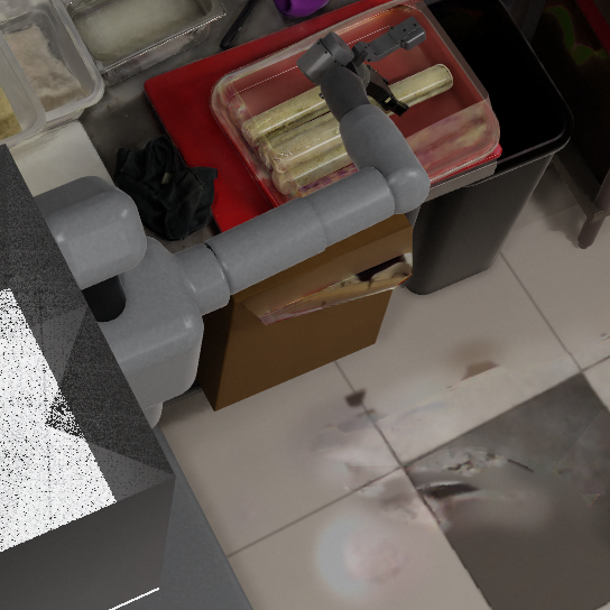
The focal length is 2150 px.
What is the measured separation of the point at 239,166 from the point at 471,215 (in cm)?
75.5

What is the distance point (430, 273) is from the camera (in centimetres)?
451.0

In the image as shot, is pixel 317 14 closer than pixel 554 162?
Yes

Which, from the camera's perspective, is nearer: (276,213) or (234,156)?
(276,213)

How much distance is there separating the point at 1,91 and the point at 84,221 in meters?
0.713

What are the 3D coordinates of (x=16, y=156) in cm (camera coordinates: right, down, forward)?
(-48.9, -25.2, 364.0)

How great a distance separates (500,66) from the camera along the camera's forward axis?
433.5cm

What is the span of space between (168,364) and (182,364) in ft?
0.101

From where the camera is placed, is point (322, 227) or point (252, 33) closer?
point (322, 227)

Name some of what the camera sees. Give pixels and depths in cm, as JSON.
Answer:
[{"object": "pale yellow cylinder", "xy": [417, 83], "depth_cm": 374.7}, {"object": "dark cloth", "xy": [173, 191], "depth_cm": 363.5}]

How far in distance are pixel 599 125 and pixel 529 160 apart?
0.392m

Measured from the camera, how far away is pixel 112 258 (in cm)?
292.2

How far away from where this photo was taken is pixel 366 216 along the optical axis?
3227 mm

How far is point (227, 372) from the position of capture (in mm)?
4121

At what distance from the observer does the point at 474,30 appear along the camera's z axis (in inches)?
171.54

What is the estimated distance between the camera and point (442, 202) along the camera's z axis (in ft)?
13.789

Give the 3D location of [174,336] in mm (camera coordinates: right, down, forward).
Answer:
(-187, 46, 3068)

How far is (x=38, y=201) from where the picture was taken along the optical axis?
2.957 metres
